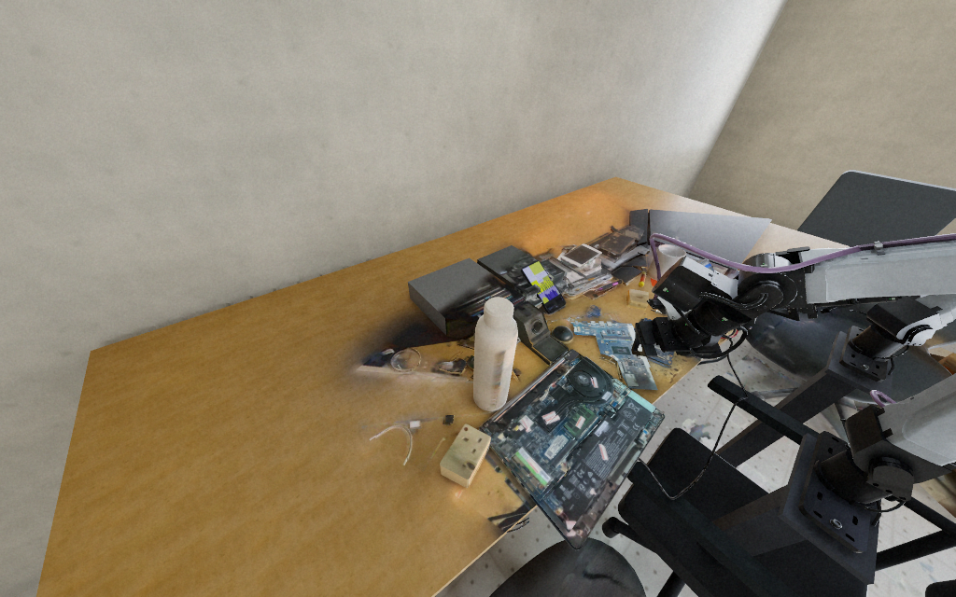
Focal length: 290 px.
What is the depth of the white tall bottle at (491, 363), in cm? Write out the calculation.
Actual size ≈ 6.9 cm
Opposite edges: (474, 362), (512, 365)
Apparent size = √((512 - 474)² + (365 - 362)²) = 38 px
Depth = focal length × actual size / apparent size = 290 × 6.9 / 38 = 52.7 cm
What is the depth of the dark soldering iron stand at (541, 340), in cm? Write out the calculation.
Actual size ≈ 16.8 cm
Opposite edges: (517, 306), (555, 360)
Apparent size = √((555 - 517)² + (360 - 306)²) = 66 px
Depth = focal length × actual size / apparent size = 290 × 16.8 / 66 = 73.8 cm
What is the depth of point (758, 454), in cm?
130.2
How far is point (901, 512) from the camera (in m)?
1.151
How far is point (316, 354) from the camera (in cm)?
69.9
